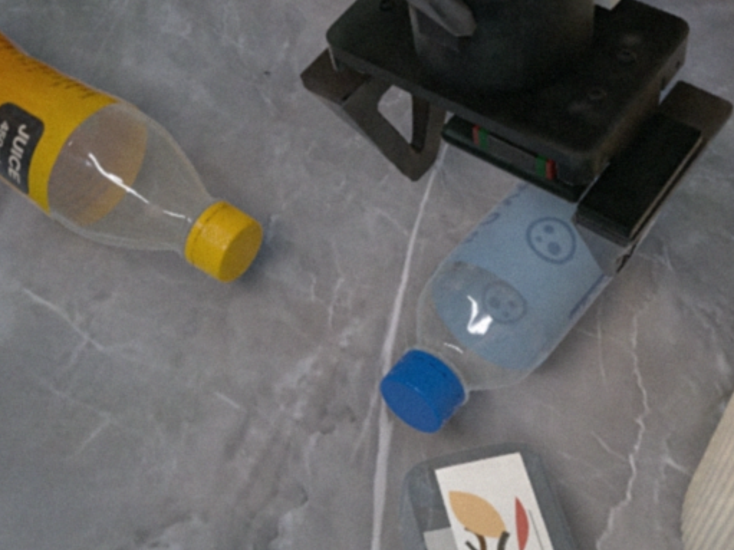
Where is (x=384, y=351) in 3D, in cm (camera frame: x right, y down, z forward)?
(0.8, 3.3, 45.9)

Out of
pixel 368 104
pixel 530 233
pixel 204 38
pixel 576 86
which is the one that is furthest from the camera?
pixel 204 38

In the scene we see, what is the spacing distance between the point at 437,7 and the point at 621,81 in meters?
0.07

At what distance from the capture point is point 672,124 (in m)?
0.34

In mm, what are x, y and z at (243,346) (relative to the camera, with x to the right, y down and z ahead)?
(-53, 31, 458)

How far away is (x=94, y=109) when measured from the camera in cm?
45.3

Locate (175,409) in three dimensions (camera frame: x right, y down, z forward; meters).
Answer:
(-0.078, 0.056, 0.438)

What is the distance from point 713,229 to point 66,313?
0.998 feet

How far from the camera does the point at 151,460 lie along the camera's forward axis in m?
0.42

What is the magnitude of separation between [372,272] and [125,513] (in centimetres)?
15.3

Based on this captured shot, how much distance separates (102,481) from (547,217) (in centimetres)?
20.6

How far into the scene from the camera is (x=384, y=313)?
0.47m

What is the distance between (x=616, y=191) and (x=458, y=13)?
77 mm

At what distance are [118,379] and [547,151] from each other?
0.721 feet

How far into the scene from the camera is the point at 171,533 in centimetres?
40.6

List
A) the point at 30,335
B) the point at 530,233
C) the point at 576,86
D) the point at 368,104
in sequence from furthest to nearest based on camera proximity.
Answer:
the point at 30,335 > the point at 530,233 > the point at 368,104 > the point at 576,86

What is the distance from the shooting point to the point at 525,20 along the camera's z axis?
0.30 m

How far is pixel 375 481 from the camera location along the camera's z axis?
0.42 metres

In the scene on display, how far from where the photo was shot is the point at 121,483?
1.369 ft

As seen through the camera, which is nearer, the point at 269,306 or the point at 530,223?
the point at 530,223

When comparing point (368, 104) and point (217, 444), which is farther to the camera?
point (217, 444)

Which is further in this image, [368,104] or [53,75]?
[53,75]

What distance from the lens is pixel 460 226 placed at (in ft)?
1.65
